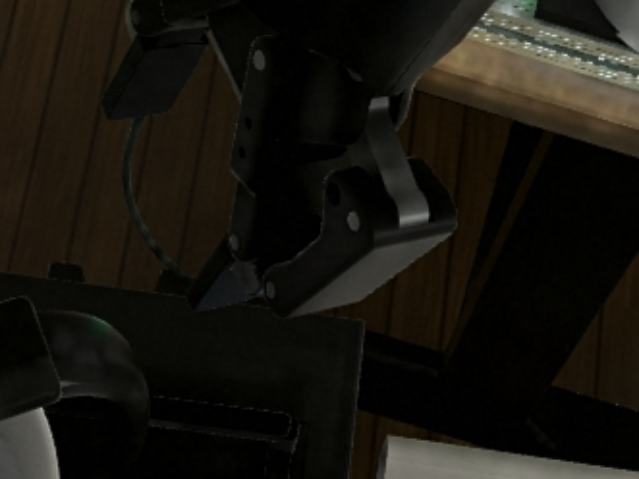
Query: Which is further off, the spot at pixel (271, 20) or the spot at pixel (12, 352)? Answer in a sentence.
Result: When the spot at pixel (271, 20) and the spot at pixel (12, 352) are compared by camera distance, the farther is the spot at pixel (12, 352).
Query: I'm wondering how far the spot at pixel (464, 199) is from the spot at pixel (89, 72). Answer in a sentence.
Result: A string stretched from the spot at pixel (89, 72) to the spot at pixel (464, 199) would measure 0.42 m.
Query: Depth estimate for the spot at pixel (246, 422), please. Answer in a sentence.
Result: In camera coordinates, the spot at pixel (246, 422) has a depth of 0.69 m.
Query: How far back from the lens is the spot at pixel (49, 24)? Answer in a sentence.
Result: The estimated depth of the spot at pixel (49, 24) from the camera is 1.85 m.
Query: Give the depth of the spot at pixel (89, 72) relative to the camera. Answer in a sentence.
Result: The camera sees the spot at pixel (89, 72) at a depth of 1.83 m.
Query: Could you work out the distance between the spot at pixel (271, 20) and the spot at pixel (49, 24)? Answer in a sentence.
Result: The vector from the spot at pixel (271, 20) to the spot at pixel (49, 24) has a length of 1.49 m.
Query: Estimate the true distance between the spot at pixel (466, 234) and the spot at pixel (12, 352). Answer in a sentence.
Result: The spot at pixel (466, 234) and the spot at pixel (12, 352) sit about 1.26 m from each other.
